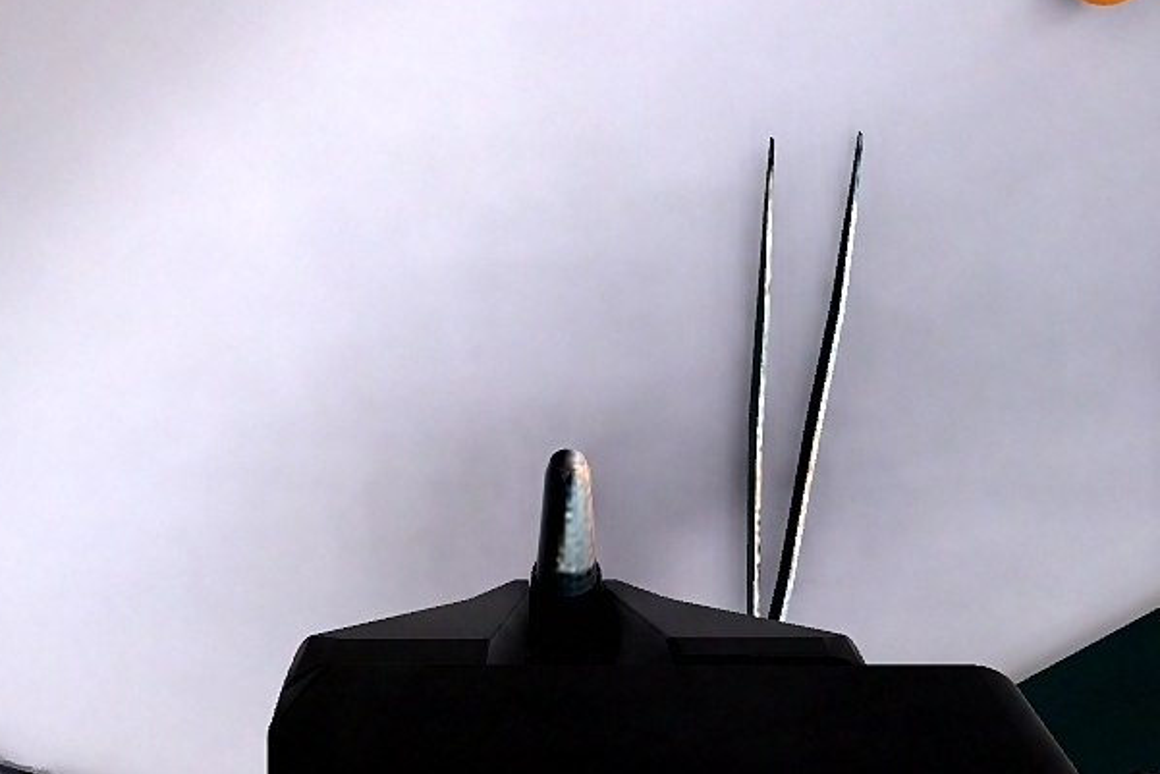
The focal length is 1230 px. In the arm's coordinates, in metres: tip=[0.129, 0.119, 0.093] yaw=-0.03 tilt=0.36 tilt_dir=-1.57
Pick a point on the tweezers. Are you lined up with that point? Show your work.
Tweezers: pixel (825, 377)
Spot straight below the gripper: (561, 514)
Error right in the picture ≈ 0.042 m
Error up in the picture ≈ 0.033 m
Picture right, in the arm's axes = (cos(yaw), sin(yaw)) = (cos(-0.03), sin(-0.03)) = (1.000, -0.030)
Picture up, in the arm's axes = (-sin(yaw), cos(yaw)) = (0.030, 1.000)
Move = error right × picture right + error up × picture up = 0.042 × (1.000, -0.030) + 0.033 × (0.030, 1.000) = (0.043, 0.032) m
Target = tip + move = (0.129, 0.119) + (0.043, 0.032) = (0.172, 0.151) m
Distance to move = √(0.043² + 0.032²) = 0.054 m
Lined up (within 0.02 m)? 0.054 ≥ 0.02, so no
